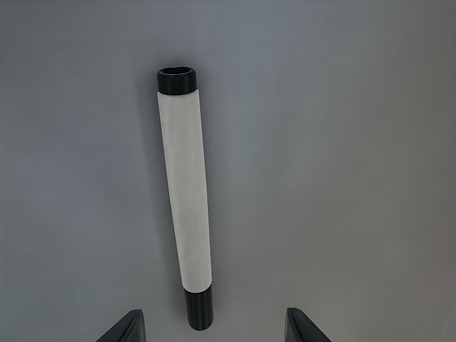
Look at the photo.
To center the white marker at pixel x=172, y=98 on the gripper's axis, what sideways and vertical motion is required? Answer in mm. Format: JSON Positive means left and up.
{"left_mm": 9, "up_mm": 64}
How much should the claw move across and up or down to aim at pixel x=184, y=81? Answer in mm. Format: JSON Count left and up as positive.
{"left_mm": 6, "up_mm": 68}
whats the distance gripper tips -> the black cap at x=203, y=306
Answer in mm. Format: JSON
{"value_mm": 27}
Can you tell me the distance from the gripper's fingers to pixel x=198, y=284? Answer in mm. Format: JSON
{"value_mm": 21}
